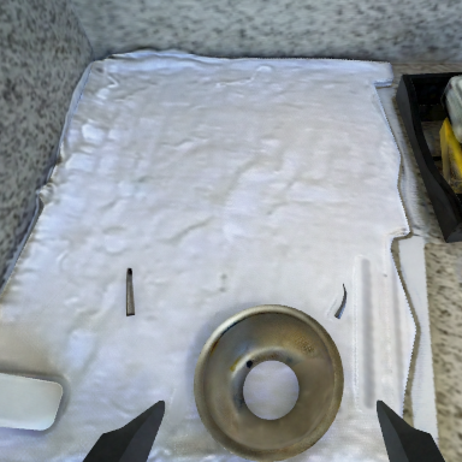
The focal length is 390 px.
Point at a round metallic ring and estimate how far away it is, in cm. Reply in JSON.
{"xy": [307, 353], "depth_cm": 24.7}
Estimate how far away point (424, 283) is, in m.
0.295
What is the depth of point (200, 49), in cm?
42.9
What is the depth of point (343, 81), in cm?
41.3
